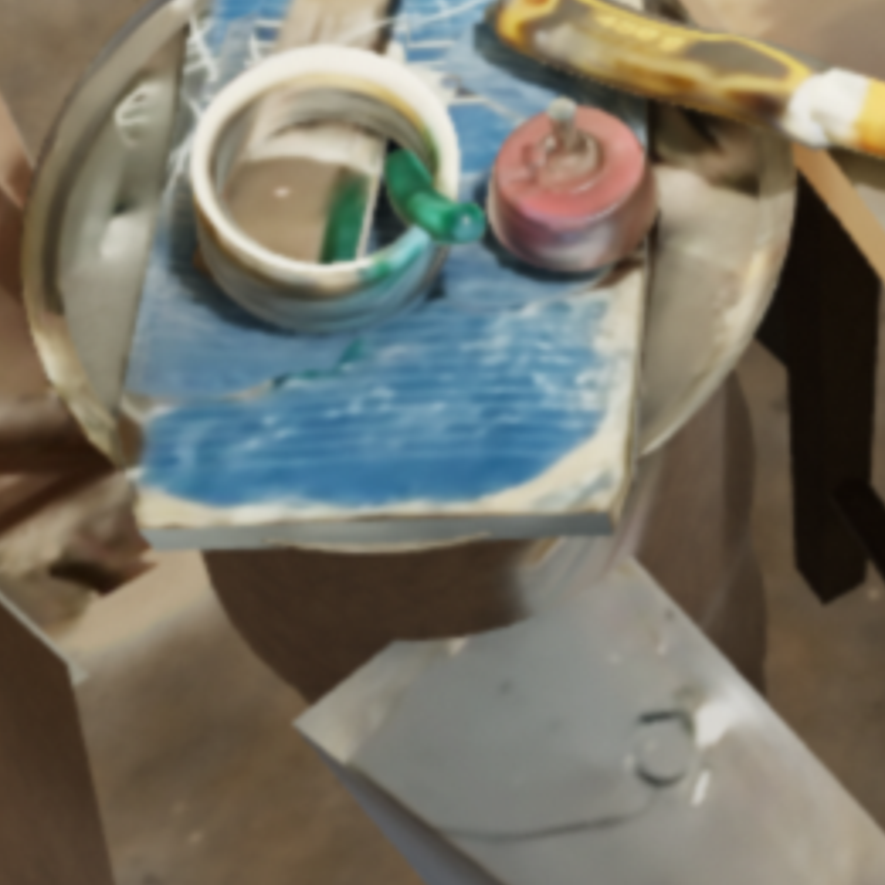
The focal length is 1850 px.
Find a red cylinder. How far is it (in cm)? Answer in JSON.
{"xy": [601, 211], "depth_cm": 66.5}
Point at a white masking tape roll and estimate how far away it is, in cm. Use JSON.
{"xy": [317, 89], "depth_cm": 71.6}
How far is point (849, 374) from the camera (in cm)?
105.9
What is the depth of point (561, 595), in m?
0.792
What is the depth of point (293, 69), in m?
0.705
